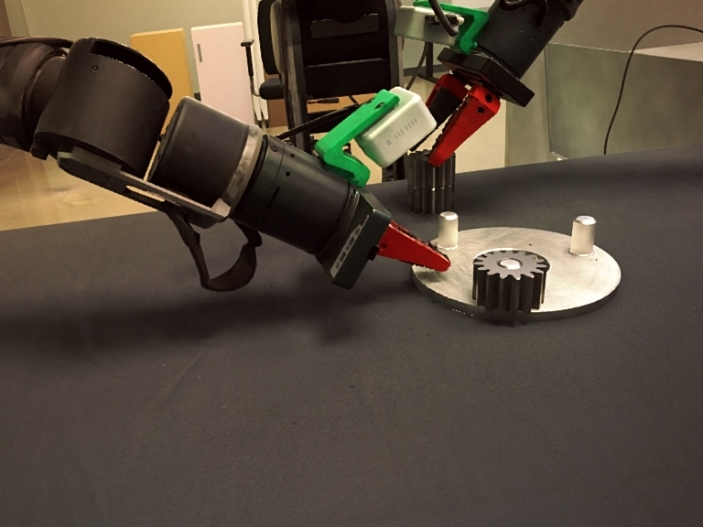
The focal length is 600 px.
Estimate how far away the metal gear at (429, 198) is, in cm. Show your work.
True size ≈ 4.2 cm
Opposite edges: (408, 199), (454, 198)
Size in pixels = √((454 − 408)² + (199 − 198)²) = 46 px
Distance from the camera = focal length × true size / size in pixels = 600 × 4.2 / 46 = 54.8 cm
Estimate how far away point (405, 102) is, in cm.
35.2
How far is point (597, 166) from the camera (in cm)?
62.6
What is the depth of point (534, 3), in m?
0.460
